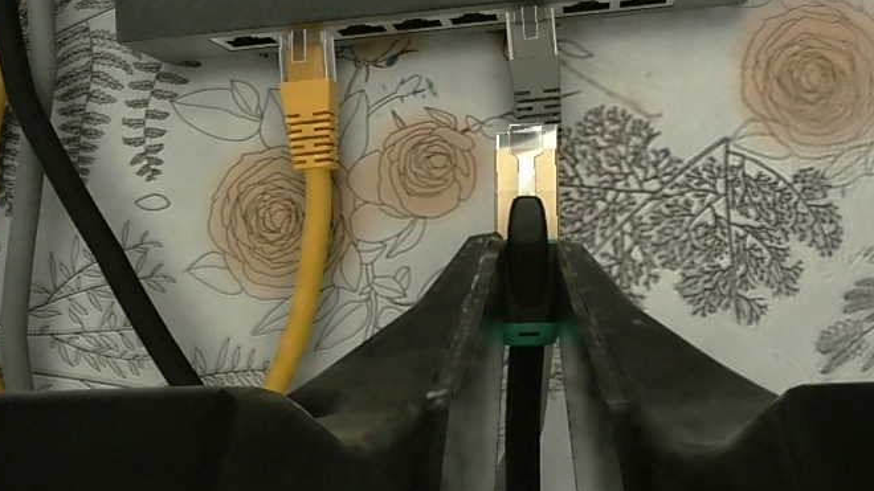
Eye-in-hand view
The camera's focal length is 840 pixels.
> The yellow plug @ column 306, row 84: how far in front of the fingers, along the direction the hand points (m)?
0.064 m.
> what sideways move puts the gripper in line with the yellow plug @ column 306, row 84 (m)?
0.054 m to the left.
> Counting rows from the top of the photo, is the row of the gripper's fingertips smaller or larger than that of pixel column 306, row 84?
Larger.
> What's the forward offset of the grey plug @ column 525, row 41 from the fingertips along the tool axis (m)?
0.070 m.
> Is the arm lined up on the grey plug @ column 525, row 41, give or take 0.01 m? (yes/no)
No.
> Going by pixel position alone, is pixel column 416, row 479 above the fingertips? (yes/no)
No.
